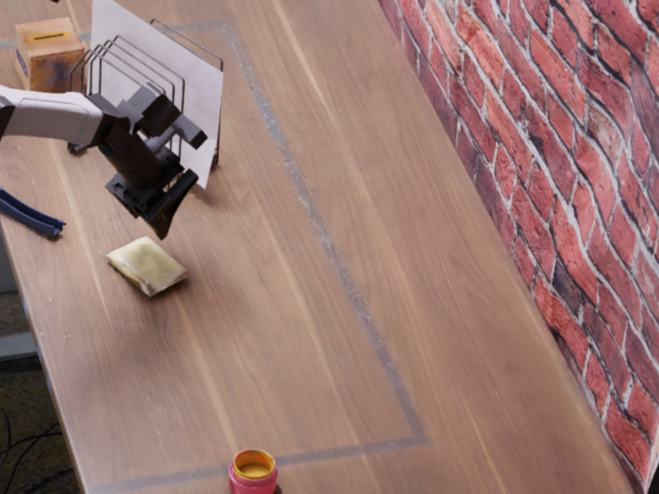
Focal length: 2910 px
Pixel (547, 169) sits 425cm from the camera.
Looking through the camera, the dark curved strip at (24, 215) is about 436cm away.
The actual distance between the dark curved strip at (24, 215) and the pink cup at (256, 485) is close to 67cm.
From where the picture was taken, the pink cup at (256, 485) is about 393cm away.
